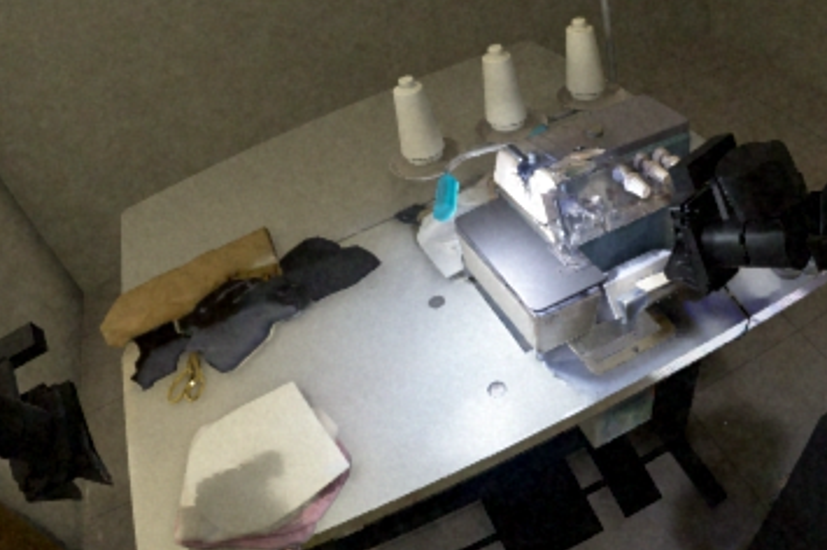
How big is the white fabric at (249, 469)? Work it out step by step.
Actual size ≈ 18.7 cm
Edges: (196, 505), (319, 423)
Apparent size = √((319 - 196)² + (505 - 423)²) = 148 px
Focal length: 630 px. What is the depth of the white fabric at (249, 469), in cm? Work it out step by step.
Distance from the camera = focal length × actual size / apparent size = 630 × 18.7 / 148 = 79.6 cm
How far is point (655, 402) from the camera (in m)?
1.301
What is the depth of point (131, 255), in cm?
125.5
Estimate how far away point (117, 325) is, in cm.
106.7
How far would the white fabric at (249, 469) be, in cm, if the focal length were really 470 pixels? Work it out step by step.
Distance from the camera = focal length × actual size / apparent size = 470 × 18.7 / 148 = 59.4 cm
